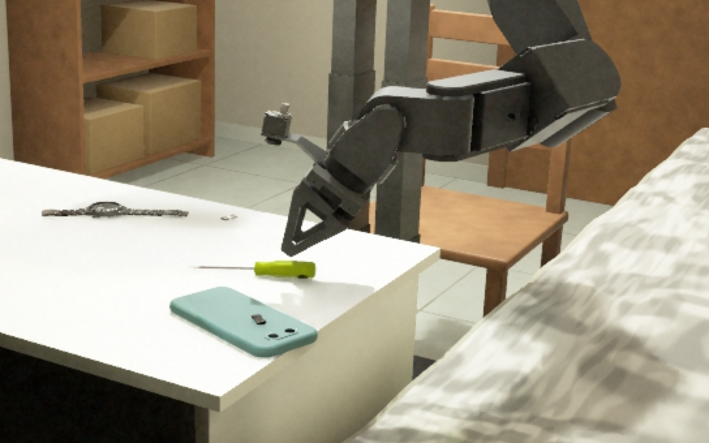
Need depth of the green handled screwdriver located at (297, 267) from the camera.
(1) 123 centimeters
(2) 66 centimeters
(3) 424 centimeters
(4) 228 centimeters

1

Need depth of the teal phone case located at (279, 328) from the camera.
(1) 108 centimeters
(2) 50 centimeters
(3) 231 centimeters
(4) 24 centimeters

1

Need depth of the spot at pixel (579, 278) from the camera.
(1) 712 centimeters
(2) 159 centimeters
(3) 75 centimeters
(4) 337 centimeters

2

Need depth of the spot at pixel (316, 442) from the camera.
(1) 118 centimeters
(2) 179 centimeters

1

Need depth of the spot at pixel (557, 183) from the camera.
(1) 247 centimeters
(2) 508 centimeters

1

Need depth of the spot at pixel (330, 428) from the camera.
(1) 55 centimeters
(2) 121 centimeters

2

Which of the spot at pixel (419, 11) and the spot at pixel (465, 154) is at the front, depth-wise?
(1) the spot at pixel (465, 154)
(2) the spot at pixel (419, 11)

1

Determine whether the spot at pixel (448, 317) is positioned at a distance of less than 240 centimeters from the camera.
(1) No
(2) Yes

1

